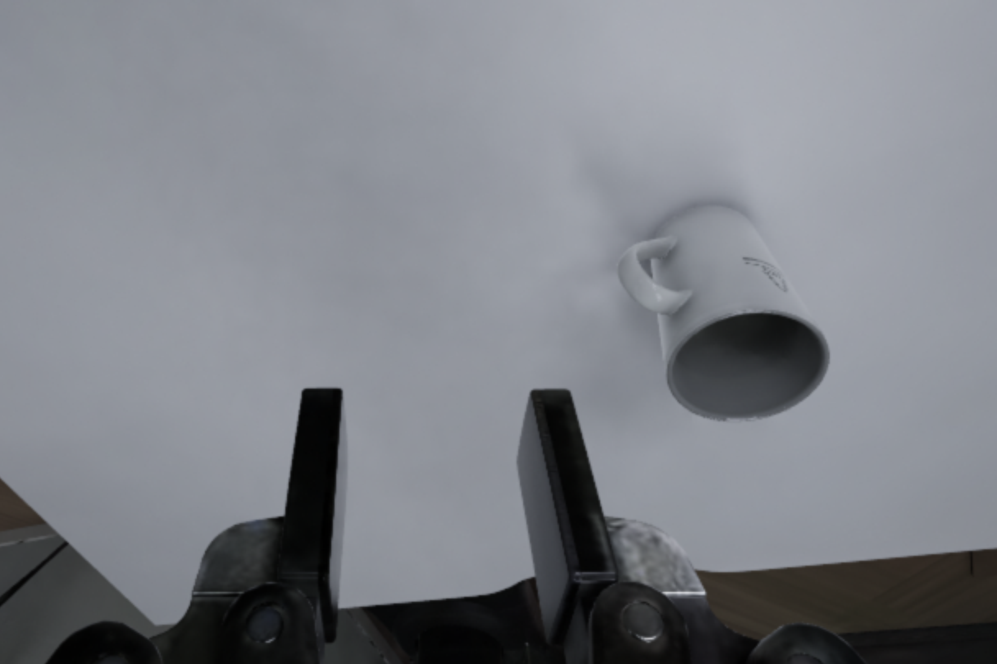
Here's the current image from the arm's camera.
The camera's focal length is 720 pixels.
Q: In 3D, how far are the fingertips from the white cup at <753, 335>?
A: About 398 mm
Q: which way to nudge the arm for the point at <696, 163>, left or right
A: Right
Q: Does the end effector need a leftward or rightward shift to align with the point at <502, 328>?
A: Right
Q: What's the horizontal offset of the point at <786, 368> from the tool tip in this view?
A: Right by 226 mm
Q: How far ahead of your fingertips is the point at <696, 163>, counting only the way the gripper faces?
A: About 330 mm
Q: What's the along-axis gap between the gripper tips and the point at <786, 368>?
A: About 215 mm
